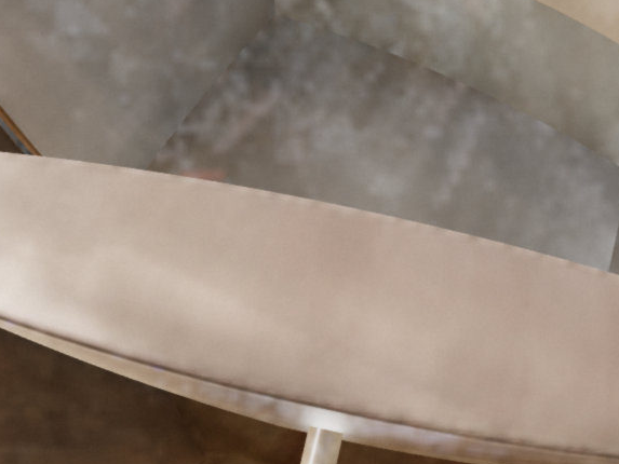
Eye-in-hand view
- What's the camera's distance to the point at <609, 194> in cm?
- around 75.6 cm
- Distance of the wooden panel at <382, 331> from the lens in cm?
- around 3.8 cm
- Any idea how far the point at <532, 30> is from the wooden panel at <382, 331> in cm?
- around 82.8 cm
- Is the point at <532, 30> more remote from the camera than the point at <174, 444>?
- yep
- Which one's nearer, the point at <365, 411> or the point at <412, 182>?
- the point at <365, 411>
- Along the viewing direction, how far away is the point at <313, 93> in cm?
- around 84.0 cm
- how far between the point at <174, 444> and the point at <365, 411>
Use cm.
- around 55.7 cm
